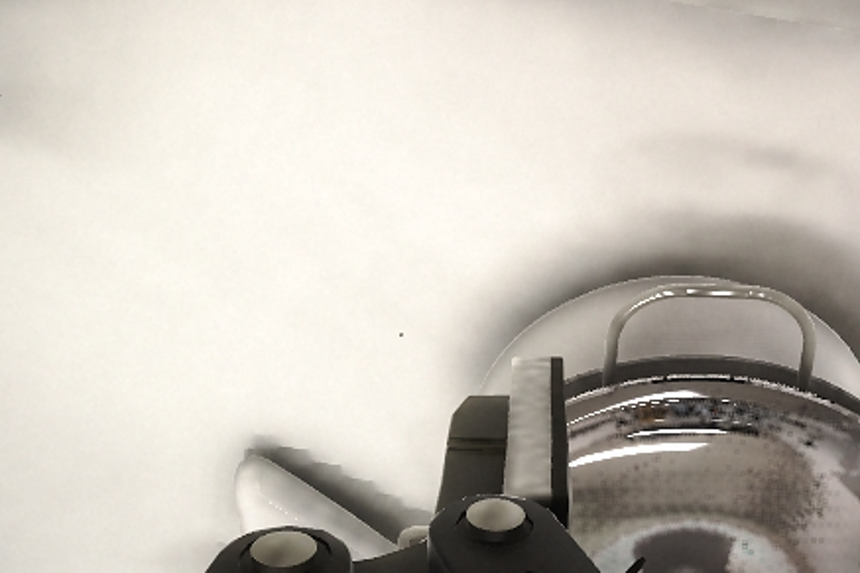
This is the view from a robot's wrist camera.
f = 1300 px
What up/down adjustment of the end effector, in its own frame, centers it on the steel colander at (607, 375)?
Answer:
Down 0.9 inches.
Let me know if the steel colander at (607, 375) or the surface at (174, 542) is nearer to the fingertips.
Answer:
The steel colander at (607, 375).
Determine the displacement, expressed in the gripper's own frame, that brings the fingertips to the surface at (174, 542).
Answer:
Left 4.8 inches / down 3.8 inches / forward 4.8 inches.
